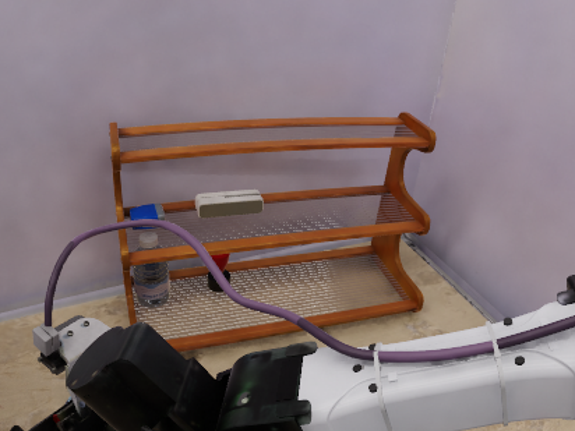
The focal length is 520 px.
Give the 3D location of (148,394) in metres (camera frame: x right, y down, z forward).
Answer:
(-0.089, 0.110, 0.309)

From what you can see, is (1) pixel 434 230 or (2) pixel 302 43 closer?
(2) pixel 302 43

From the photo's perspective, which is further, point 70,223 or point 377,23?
point 377,23

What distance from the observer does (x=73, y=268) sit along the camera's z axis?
33.50 inches

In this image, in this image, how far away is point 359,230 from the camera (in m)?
0.811

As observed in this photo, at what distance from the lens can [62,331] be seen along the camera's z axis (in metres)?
0.402

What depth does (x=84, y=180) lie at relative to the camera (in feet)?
2.581

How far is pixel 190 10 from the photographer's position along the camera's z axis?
0.731m

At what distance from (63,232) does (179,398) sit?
1.925 feet

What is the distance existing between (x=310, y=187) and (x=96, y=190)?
0.402 m

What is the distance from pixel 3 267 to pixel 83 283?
0.149 meters

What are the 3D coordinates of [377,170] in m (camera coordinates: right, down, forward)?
(0.183, -0.093, 1.063)

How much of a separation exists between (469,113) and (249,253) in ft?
1.657

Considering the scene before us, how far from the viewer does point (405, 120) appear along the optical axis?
86.9 centimetres

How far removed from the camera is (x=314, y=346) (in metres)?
0.330

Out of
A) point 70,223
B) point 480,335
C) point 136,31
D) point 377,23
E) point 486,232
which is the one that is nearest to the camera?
point 480,335

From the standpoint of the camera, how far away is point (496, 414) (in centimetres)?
27.7
